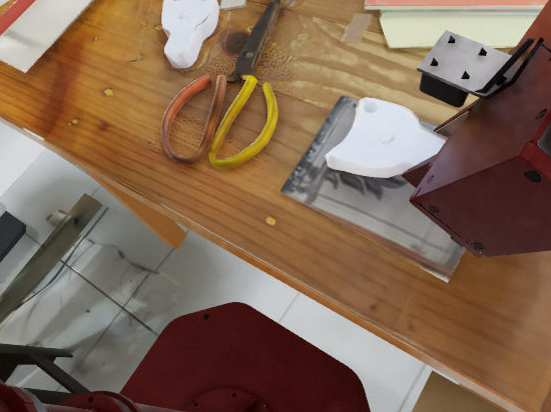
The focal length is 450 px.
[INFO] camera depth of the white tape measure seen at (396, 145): 0.303 m
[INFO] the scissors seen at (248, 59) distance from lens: 0.417 m
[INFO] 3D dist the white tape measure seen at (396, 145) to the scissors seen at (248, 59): 0.180 m
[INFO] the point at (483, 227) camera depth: 0.184 m
